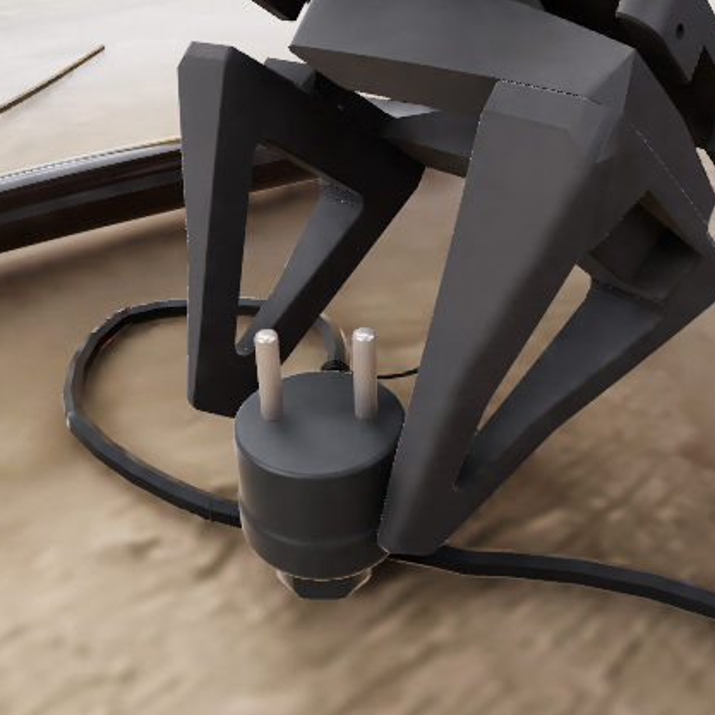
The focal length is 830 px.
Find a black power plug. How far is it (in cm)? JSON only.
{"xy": [321, 486], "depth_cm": 13.0}
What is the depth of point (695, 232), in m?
0.126
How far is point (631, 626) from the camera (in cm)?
14.1
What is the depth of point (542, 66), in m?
0.107
